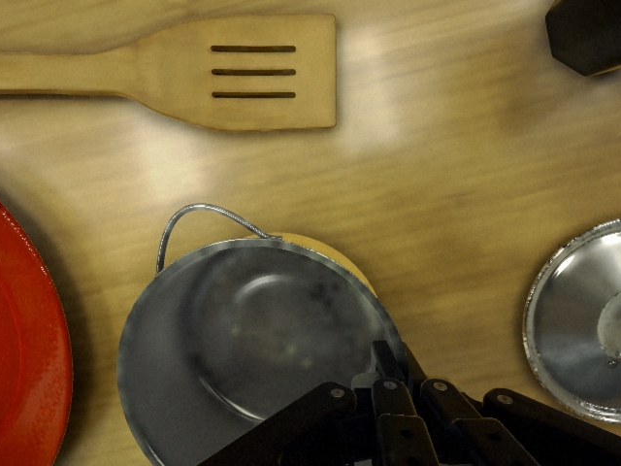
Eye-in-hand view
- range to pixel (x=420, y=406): 11.9 cm
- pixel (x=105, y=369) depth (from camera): 20.7 cm
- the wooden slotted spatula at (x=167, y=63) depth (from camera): 17.9 cm
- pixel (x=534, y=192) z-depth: 19.0 cm
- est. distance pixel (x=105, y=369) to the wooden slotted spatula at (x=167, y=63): 18.3 cm
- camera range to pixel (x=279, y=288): 18.7 cm
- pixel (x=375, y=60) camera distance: 18.5 cm
